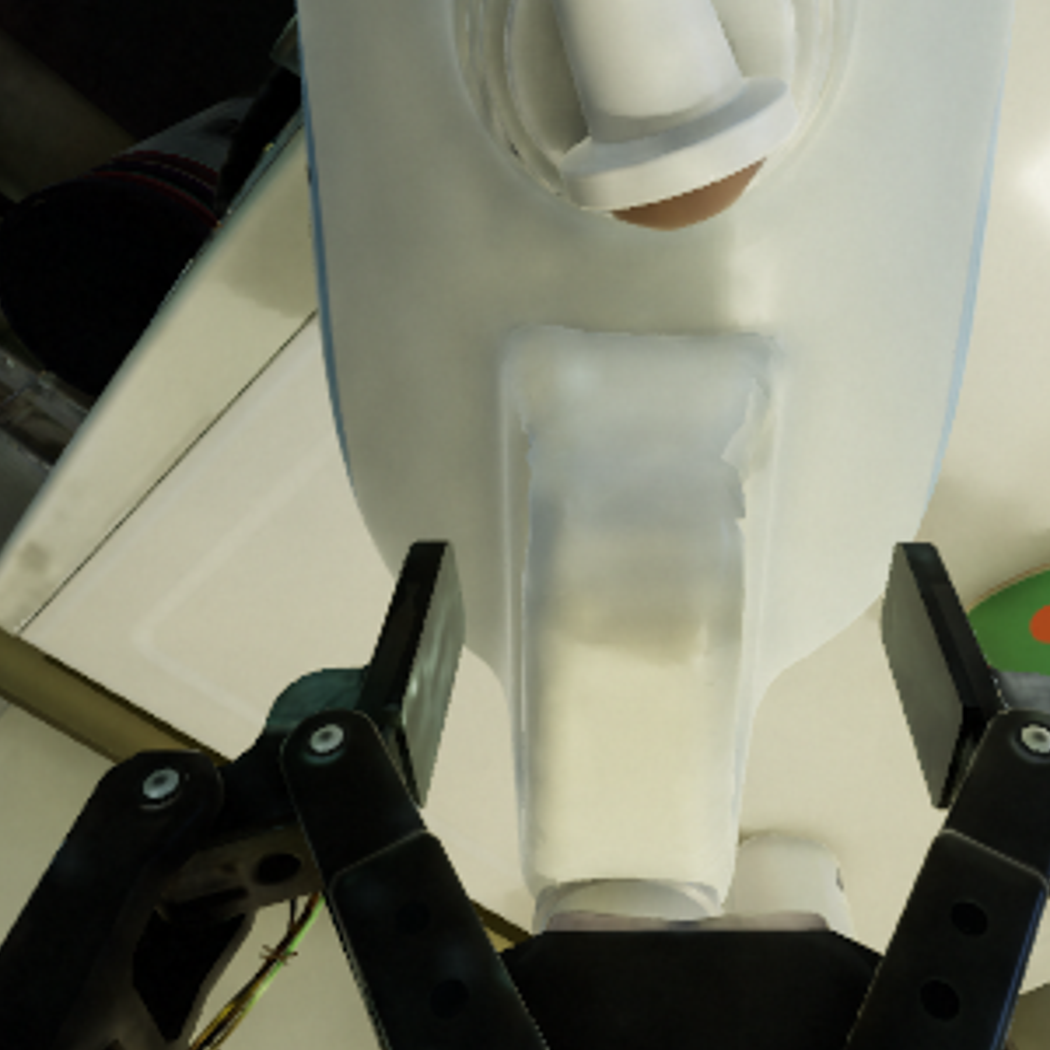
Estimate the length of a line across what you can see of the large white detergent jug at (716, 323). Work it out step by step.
Physical size ≈ 14.6 cm
Opposite edges: (318, 316), (972, 328)
Size in pixels = √((972 − 318)² + (328 − 316)²) = 654 px
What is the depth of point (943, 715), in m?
0.131
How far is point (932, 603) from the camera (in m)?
0.140
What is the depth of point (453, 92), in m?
0.163
